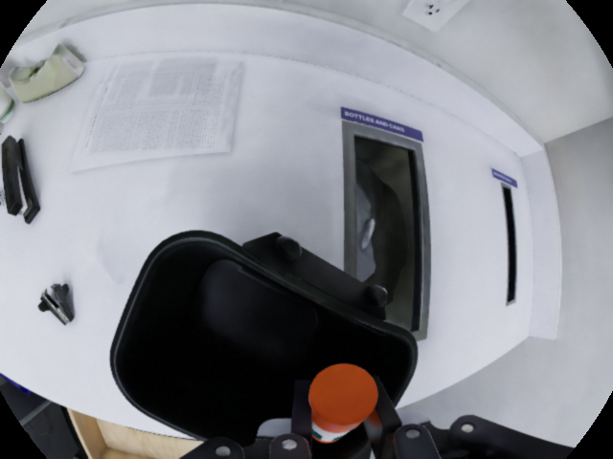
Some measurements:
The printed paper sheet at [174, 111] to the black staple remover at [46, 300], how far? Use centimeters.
32.0 centimetres
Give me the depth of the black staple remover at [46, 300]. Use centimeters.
16.7 centimetres
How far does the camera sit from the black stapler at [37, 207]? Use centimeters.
18.6 centimetres
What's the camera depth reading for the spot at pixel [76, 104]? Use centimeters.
22.0 centimetres
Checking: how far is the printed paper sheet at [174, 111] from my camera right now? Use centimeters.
27.0 centimetres
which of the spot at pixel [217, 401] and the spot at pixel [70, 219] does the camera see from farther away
the spot at pixel [70, 219]
